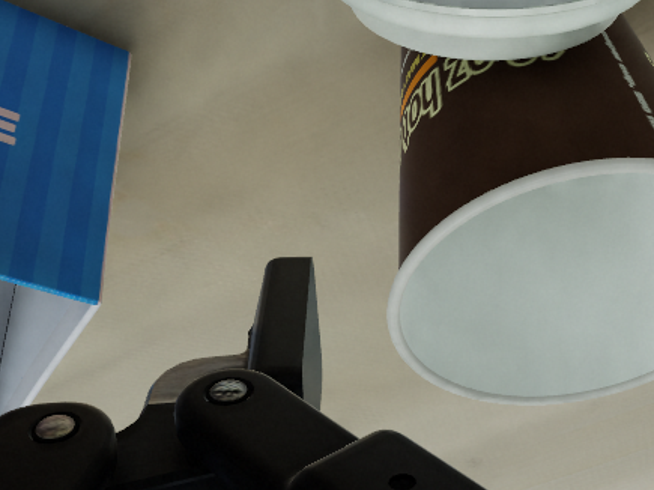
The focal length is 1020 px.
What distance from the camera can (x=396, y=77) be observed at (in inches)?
12.52

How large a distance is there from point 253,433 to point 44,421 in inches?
0.90

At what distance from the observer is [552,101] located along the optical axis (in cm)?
21.9

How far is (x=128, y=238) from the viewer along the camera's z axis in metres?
0.37

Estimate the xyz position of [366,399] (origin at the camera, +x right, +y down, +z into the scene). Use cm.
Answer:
(1.8, 6.9, 46.2)

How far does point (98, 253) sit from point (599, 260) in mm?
135

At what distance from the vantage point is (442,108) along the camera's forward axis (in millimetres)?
238

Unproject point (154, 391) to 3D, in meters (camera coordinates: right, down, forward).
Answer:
(-0.021, 0.018, 0.129)

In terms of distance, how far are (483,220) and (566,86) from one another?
0.255ft

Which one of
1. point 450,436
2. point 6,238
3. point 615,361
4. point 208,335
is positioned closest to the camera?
point 6,238

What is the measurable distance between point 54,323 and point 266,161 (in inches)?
3.96

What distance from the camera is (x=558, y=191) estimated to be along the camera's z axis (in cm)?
29.8

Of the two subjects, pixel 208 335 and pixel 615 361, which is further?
pixel 208 335

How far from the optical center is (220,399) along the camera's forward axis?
114mm

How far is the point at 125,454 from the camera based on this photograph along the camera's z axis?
0.12 m

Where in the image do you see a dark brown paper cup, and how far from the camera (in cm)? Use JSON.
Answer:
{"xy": [573, 293], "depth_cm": 28.0}

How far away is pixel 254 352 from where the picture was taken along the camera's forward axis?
0.429 ft

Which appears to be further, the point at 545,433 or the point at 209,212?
the point at 545,433
